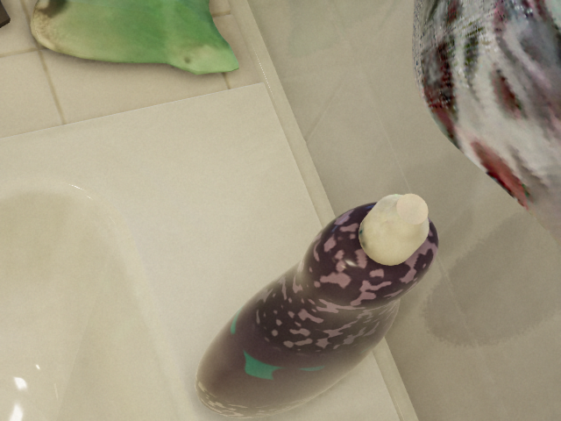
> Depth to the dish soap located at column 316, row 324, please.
~0.59 meters.
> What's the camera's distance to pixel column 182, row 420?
~0.72 meters.
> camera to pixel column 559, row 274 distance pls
~0.58 meters.
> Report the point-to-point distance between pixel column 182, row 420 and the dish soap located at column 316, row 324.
~0.16 meters.
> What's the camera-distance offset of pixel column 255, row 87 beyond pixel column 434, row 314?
~0.12 meters.
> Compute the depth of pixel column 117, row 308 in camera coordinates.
~0.78 meters.
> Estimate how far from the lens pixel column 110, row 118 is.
~0.78 meters.
